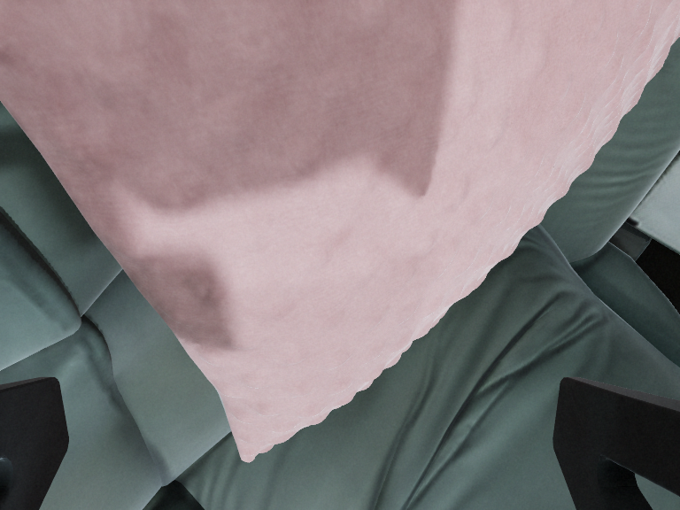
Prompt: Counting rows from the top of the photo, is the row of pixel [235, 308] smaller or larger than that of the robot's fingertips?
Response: smaller

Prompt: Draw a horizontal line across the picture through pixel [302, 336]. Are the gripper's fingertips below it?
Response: yes

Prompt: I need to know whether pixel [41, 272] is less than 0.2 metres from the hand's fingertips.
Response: yes

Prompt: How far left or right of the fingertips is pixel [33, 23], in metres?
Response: left: 0.045 metres

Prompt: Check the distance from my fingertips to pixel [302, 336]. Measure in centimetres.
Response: 5.7 centimetres

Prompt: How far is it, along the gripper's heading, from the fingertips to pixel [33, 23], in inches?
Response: 0.4 inches

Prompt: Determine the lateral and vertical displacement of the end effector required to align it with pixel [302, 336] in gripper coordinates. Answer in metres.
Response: left: 0.006 metres / down: 0.012 metres

